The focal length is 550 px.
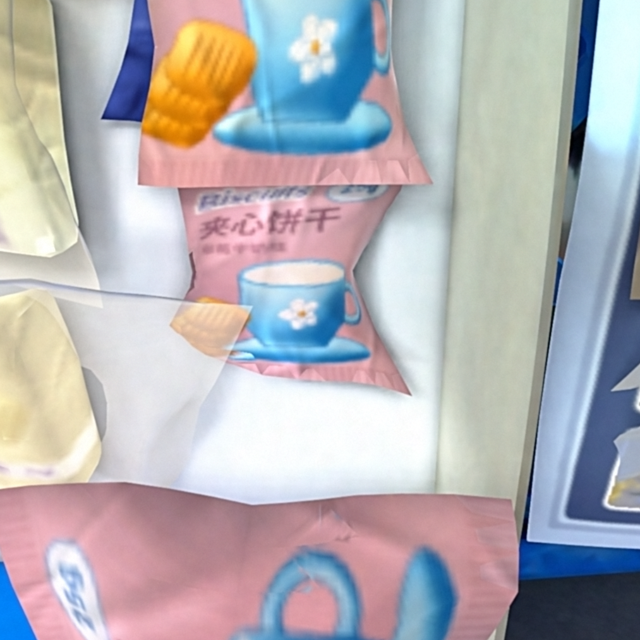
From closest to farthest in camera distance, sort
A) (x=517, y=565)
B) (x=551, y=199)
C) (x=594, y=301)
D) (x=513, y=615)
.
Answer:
(x=517, y=565)
(x=551, y=199)
(x=594, y=301)
(x=513, y=615)

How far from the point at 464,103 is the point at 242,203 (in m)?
0.079

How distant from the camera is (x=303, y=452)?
8.52 inches

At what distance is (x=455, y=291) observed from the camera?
7.70 inches

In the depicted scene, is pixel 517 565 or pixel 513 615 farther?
pixel 513 615

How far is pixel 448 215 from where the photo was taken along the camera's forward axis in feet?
0.649

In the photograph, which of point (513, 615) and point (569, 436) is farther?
point (513, 615)

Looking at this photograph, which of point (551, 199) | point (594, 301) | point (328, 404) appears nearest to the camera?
point (551, 199)

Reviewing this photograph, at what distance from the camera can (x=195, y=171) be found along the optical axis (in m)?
0.175

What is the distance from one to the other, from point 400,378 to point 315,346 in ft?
0.110

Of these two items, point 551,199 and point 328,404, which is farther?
point 328,404

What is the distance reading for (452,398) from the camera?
20.0cm

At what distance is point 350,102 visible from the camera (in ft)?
0.515

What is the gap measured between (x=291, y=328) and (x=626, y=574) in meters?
0.236

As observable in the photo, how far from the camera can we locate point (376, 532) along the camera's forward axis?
102mm

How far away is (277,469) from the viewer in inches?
8.57

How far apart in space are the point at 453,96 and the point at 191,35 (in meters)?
0.087

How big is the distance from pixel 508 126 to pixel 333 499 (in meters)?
0.111

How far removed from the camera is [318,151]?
0.559 ft

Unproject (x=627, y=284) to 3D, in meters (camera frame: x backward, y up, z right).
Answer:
(-0.184, 0.011, 0.100)

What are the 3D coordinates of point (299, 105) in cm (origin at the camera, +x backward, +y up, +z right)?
(-15.8, 5.9, -0.6)

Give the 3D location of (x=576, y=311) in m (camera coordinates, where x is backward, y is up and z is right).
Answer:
(-0.192, 0.002, 0.088)
